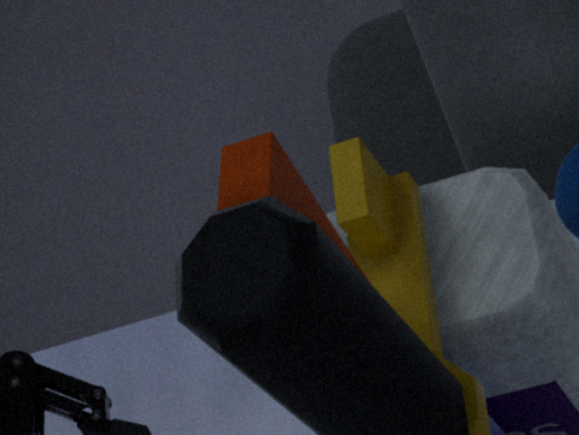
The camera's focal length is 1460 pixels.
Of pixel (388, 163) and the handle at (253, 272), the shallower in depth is the handle at (253, 272).
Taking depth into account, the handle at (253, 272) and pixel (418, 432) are 2.8 in apart.
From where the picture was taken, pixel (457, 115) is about 39.6 in away.
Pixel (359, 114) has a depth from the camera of 51.9 in.
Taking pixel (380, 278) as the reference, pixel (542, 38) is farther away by 23.0 in.
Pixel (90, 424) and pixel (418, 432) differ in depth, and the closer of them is pixel (418, 432).
